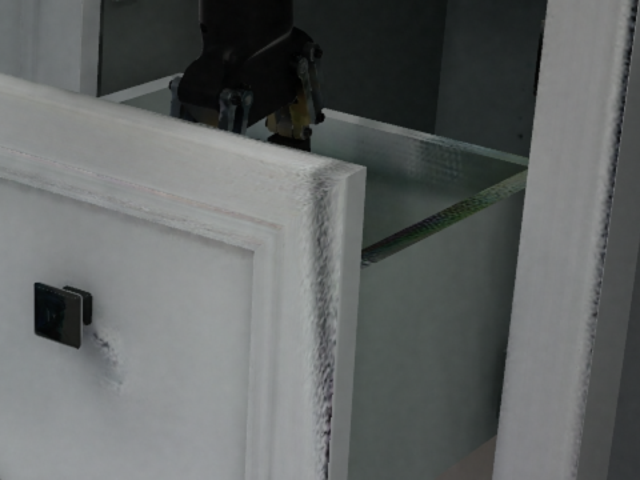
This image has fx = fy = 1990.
<question>How far is point column 174, row 72 from me, looking through this camera in cm? Reply in plain English.</question>
<answer>The image puts point column 174, row 72 at a depth of 130cm.</answer>
<question>Which has the larger distance to the camera, point column 114, row 83 or point column 243, row 420? Reply in plain English.</question>
<answer>Of the two, point column 114, row 83 and point column 243, row 420, the farther is point column 114, row 83.</answer>
<question>What is the depth value of point column 136, row 280 in cm? Reply in plain English.</question>
<answer>In camera coordinates, point column 136, row 280 has a depth of 100cm.</answer>
<question>Would point column 131, row 191 be more than 60cm from the camera in this shot? Answer yes or no.</question>
<answer>yes</answer>
<question>Which is more close to camera, point column 266, row 26 or point column 4, row 48? Reply in plain English.</question>
<answer>Out of point column 266, row 26 and point column 4, row 48, closest to the camera is point column 266, row 26.</answer>
<question>How much distance lies between point column 114, row 83 and point column 243, row 420, point to point in cm? Reply in plain English.</question>
<answer>The distance separating point column 114, row 83 and point column 243, row 420 is roughly 33cm.</answer>
